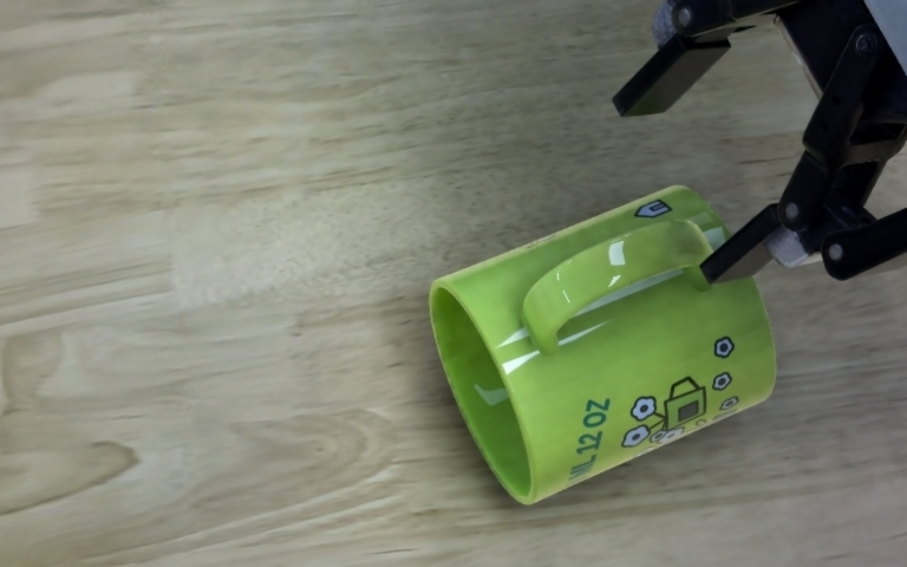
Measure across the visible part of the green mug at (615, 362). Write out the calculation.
Actual size: about 8.2 cm
Endpoints: (559, 231), (652, 449)
Size in the image = sqrt((652 - 559)^2 + (449 - 231)^2) = 237 px
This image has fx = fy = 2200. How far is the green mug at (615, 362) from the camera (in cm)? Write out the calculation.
Distance from the camera = focal length * actual size / size in the image = 2200 * 8.2 / 237 = 76.1 cm
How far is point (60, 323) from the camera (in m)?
0.84
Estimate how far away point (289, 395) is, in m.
0.82
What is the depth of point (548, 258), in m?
0.75
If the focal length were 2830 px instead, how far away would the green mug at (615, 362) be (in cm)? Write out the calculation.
Distance from the camera = focal length * actual size / size in the image = 2830 * 8.2 / 237 = 97.9 cm
